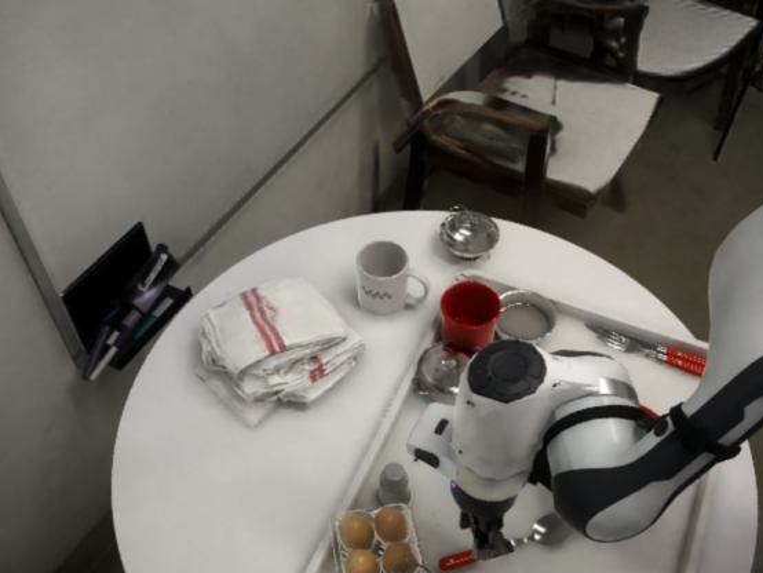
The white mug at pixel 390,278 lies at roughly 132 centimetres from the camera.
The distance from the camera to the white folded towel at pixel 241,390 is 126 centimetres.
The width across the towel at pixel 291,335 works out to 21 centimetres.
